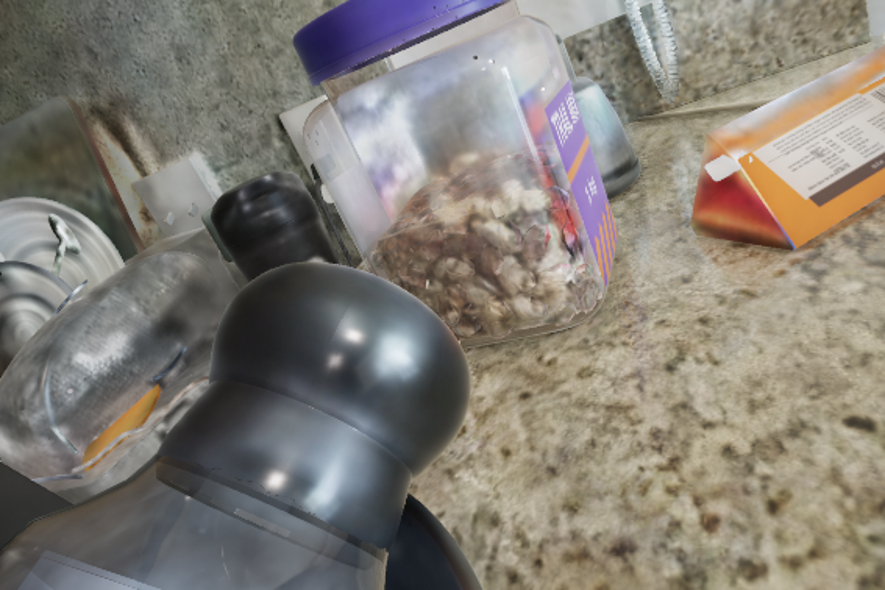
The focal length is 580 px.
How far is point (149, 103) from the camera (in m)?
0.747
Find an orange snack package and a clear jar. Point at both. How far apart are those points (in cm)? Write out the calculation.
Orange snack package: at (826, 159), depth ≈ 29.6 cm
Clear jar: at (436, 170), depth ≈ 26.0 cm
Gap across the image ≈ 19.6 cm
Depth gap = 29.6 - 26.0 = 3.6 cm
Straight-line distance = √(gap across the image² + depth gap²) = √(19.6² + 3.6²) = 19.9 cm
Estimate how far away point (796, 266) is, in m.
0.264
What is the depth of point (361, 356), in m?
0.097
